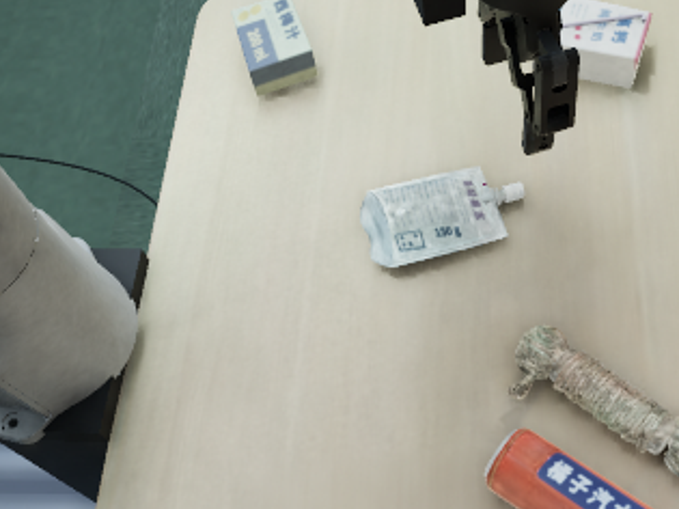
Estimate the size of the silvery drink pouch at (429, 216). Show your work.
True span ≈ 12.6 cm
Endpoints: (366, 232), (506, 197)
Span in the image = √((506 − 366)² + (232 − 197)²) = 144 px
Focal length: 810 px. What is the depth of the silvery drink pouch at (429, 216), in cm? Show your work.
Depth = focal length × true span ÷ span in the image = 810 × 12.6 ÷ 144 = 70.9 cm
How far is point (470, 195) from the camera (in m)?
0.707
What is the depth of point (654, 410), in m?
0.590
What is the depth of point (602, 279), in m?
0.680
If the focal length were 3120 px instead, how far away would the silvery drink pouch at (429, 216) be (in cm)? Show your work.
Depth = focal length × true span ÷ span in the image = 3120 × 12.6 ÷ 144 = 273.0 cm
